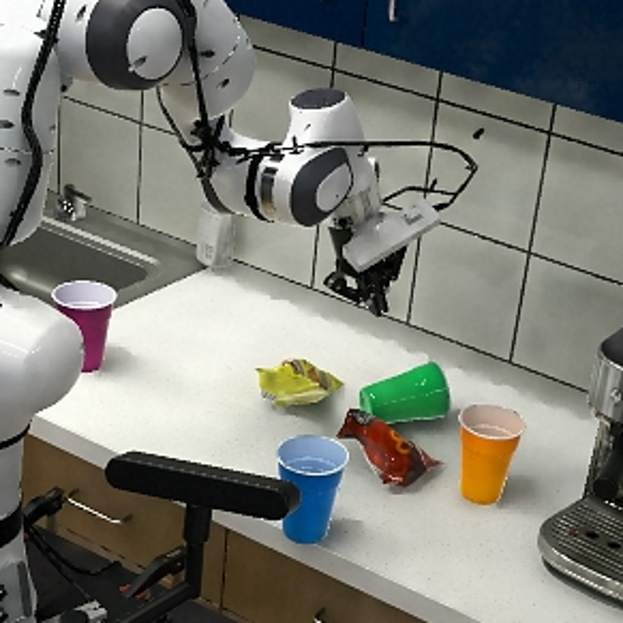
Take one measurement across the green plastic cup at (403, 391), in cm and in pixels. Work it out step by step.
Real size ≈ 13.3 cm
Edges: (359, 395), (449, 388)
Size in pixels = √((449 - 359)² + (395 - 388)²) = 90 px
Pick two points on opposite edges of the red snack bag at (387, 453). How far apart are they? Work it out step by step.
Real size ≈ 12.8 cm
Edges: (345, 423), (419, 477)
Size in pixels = √((419 - 345)² + (477 - 423)²) = 92 px
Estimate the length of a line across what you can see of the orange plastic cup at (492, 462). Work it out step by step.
Real size ≈ 13.5 cm
Edges: (492, 404), (492, 502)
Size in pixels = 502 - 404 = 98 px
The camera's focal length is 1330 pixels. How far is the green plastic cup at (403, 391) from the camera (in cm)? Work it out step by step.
Depth = focal length · real size / size in pixels = 1330 · 13.3 / 90 = 196.5 cm
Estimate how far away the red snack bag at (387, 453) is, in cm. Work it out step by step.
Depth = focal length · real size / size in pixels = 1330 · 12.8 / 92 = 185.0 cm
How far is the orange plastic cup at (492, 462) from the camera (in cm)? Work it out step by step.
Depth = focal length · real size / size in pixels = 1330 · 13.5 / 98 = 183.2 cm
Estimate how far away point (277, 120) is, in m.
2.29
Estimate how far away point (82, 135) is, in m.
2.53
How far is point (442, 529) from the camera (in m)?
1.76
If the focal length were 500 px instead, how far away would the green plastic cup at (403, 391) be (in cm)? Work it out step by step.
Depth = focal length · real size / size in pixels = 500 · 13.3 / 90 = 73.9 cm
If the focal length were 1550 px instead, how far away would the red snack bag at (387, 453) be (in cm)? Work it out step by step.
Depth = focal length · real size / size in pixels = 1550 · 12.8 / 92 = 215.7 cm
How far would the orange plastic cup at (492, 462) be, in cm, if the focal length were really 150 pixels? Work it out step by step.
Depth = focal length · real size / size in pixels = 150 · 13.5 / 98 = 20.7 cm
